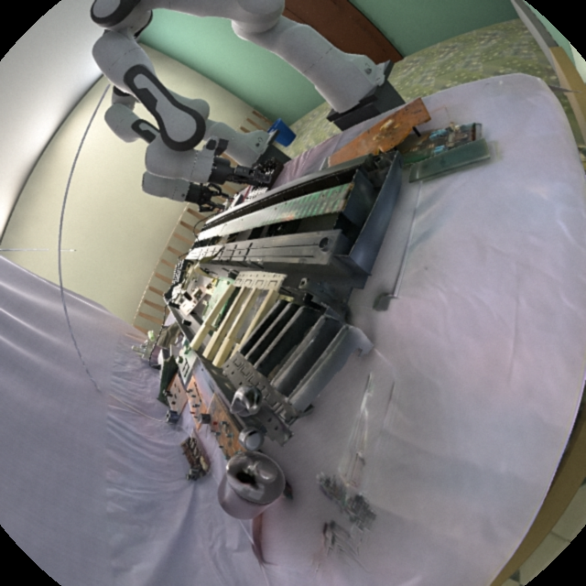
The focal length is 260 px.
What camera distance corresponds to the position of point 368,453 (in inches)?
7.70

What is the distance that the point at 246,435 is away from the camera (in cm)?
20.2

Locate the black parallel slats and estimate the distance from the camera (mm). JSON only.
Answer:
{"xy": [281, 324], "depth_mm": 296}

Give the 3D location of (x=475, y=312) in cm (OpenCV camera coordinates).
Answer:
(15.1, 1.6, 17.6)

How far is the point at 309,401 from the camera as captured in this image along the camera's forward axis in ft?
0.683

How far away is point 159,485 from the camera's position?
32.9 cm

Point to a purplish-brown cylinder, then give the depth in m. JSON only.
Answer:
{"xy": [241, 484], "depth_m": 0.187}

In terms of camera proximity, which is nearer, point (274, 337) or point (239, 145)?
point (274, 337)

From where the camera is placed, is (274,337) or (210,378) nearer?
(274,337)

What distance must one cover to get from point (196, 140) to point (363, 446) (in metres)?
0.603

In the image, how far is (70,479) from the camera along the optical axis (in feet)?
0.713

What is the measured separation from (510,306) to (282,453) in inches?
11.27

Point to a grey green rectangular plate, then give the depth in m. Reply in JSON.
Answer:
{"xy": [467, 153], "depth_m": 0.220}

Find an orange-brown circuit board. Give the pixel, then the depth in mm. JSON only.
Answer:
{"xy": [365, 145], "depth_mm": 365}

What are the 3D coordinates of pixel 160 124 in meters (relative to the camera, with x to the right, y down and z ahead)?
(-0.278, -0.355, 0.409)

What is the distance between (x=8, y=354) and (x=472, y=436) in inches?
33.21

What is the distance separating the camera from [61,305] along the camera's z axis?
83.9 cm

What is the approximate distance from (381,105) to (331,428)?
64.8 cm

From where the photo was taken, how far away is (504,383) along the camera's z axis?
0.443 feet

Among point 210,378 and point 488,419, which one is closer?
point 488,419

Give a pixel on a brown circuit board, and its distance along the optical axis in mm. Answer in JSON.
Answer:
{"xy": [175, 397], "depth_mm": 594}

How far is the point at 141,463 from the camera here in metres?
0.362
